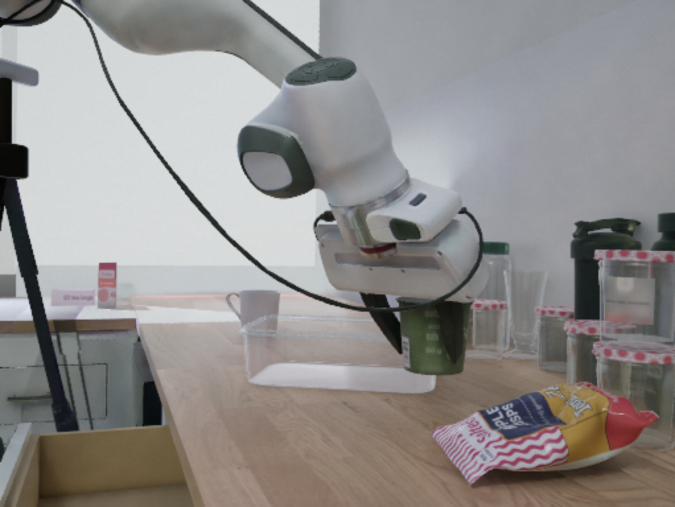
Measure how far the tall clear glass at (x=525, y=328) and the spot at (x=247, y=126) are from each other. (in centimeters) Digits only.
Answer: 64.4
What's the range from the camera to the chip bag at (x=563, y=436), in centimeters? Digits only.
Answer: 55.8
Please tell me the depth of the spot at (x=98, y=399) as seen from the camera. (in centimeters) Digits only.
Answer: 157.2
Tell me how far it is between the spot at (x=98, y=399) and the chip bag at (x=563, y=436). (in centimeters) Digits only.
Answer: 127.2
